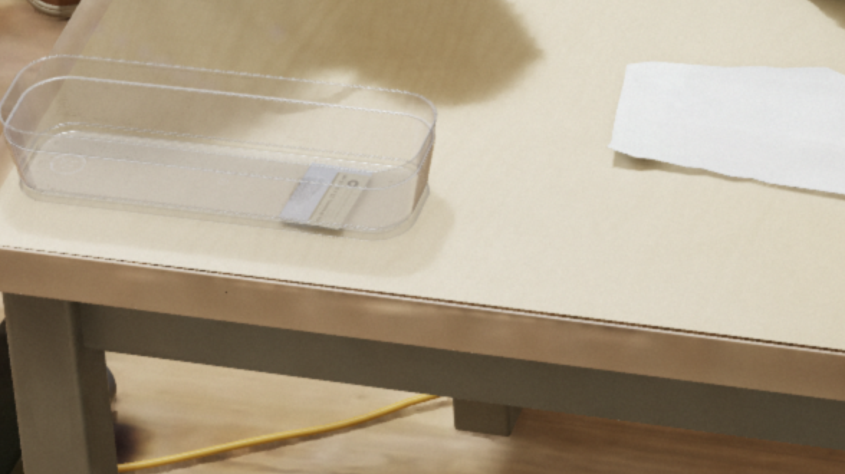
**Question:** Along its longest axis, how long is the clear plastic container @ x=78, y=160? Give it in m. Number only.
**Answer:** 0.26

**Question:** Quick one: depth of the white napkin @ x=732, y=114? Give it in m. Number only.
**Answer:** 3.52

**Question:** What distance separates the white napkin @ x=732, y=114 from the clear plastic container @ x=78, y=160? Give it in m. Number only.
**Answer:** 0.38

